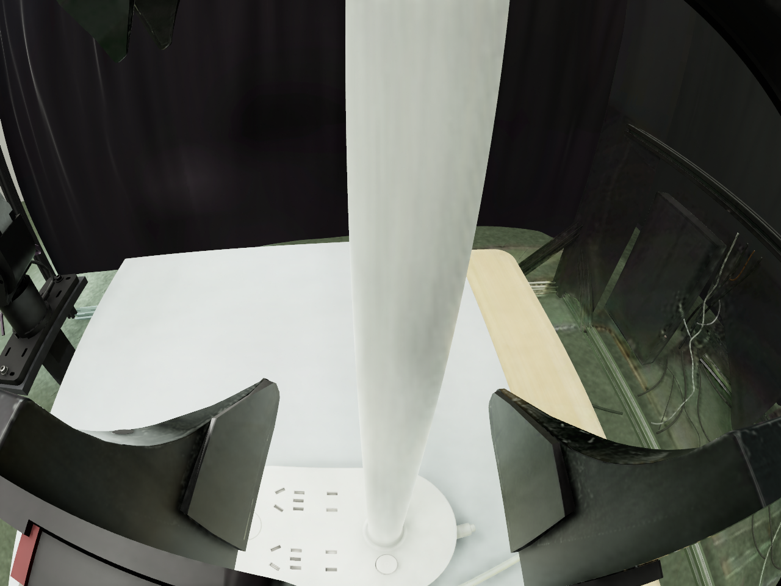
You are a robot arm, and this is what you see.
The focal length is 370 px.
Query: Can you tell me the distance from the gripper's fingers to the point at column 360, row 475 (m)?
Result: Roughly 0.144 m.
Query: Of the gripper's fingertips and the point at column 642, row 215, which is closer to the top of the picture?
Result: The point at column 642, row 215.
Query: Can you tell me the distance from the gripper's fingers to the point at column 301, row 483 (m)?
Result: Roughly 0.153 m.
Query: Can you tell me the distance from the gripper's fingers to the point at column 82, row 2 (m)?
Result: Roughly 0.322 m.
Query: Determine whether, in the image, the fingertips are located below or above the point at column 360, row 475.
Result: Above.
